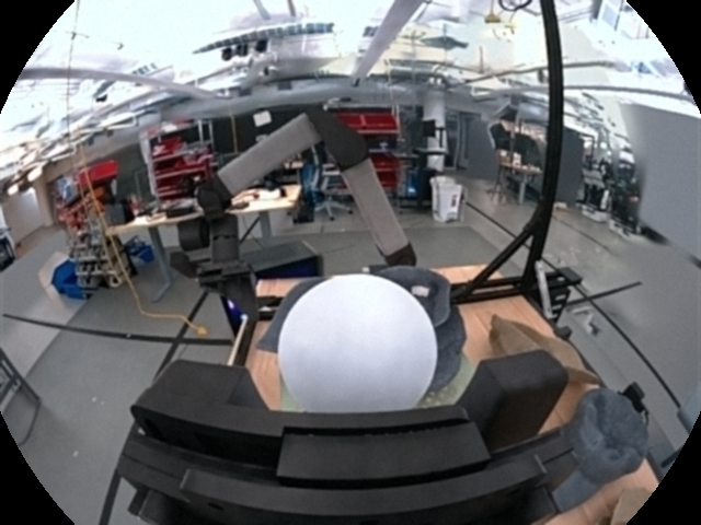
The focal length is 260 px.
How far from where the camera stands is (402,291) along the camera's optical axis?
3.45 inches

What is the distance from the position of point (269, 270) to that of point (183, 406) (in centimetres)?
121.4

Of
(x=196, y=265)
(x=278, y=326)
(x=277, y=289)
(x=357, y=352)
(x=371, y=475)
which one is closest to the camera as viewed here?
(x=371, y=475)

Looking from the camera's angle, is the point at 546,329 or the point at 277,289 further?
the point at 277,289

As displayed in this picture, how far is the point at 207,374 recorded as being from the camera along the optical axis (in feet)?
0.14

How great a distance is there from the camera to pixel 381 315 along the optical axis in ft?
0.24

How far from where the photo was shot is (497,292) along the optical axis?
24.62 inches

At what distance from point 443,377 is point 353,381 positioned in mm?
204

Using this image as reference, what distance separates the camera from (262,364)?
47.4 centimetres

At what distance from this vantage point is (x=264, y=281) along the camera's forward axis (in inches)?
29.58

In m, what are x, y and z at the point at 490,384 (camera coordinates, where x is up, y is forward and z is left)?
(-0.024, 0.042, -0.027)

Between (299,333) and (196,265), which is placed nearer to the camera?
(299,333)

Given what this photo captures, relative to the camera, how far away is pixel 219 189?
0.40 m

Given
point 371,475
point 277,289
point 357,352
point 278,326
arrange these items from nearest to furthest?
point 371,475 < point 357,352 < point 278,326 < point 277,289

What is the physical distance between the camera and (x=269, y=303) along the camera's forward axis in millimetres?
620

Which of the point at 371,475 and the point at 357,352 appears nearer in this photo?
the point at 371,475

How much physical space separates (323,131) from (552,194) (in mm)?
551

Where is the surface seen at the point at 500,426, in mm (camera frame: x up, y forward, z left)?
(-34, 41, -31)

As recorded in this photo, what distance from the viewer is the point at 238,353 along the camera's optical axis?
0.47 meters

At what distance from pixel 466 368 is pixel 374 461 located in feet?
0.99

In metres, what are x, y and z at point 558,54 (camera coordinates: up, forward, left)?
(0.480, 0.326, -0.477)

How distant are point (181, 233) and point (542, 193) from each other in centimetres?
80.6

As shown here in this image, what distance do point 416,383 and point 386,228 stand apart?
45.3 cm
